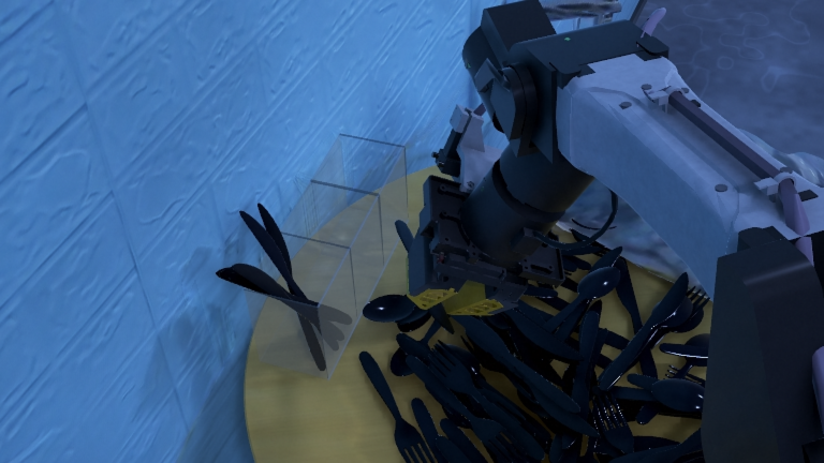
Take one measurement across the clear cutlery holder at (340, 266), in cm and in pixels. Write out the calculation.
Actual size ≈ 24.9 cm
Edge pixels: (271, 365), (382, 141)
Size in the image = √((382 − 271)² + (365 − 141)²) = 250 px
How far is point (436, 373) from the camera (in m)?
0.913
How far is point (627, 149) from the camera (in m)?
0.506
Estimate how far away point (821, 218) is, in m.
0.418
